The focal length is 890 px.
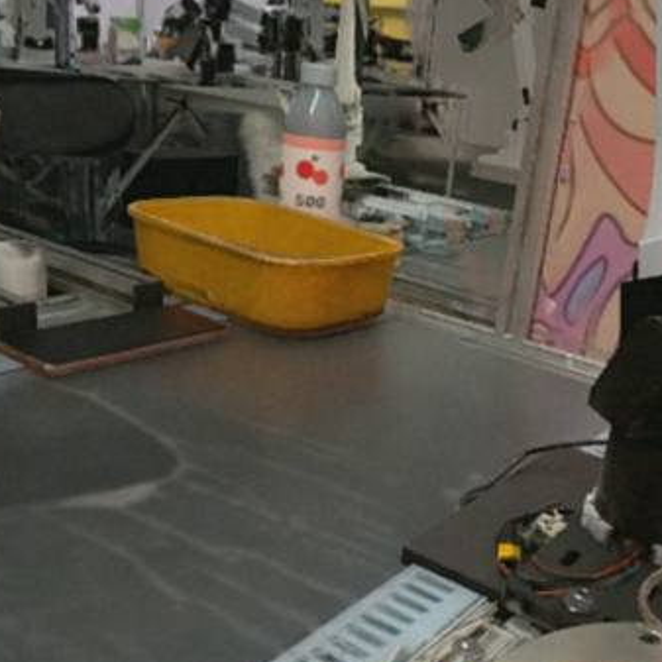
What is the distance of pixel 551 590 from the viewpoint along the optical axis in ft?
1.254

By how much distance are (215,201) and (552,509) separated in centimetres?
56.9

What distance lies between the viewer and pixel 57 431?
21.46 inches

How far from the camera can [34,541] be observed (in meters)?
0.429

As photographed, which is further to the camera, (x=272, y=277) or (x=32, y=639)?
(x=272, y=277)

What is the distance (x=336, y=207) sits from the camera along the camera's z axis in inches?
36.86

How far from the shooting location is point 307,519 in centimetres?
46.5

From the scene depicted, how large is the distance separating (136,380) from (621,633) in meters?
0.530

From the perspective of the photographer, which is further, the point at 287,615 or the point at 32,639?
the point at 287,615

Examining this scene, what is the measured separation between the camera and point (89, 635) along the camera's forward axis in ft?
1.194

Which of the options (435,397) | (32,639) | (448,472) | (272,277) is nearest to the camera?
(32,639)

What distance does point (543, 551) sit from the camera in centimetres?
41.4

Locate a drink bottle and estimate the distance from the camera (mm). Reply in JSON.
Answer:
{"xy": [311, 162], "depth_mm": 907}

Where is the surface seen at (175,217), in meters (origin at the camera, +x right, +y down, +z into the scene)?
(-0.150, -0.109, 0.901)

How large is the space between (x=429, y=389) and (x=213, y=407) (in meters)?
0.164

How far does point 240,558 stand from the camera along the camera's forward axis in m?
0.425

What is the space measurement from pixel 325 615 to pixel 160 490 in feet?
0.455

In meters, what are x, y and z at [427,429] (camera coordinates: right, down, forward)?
(0.065, 0.066, 0.591)
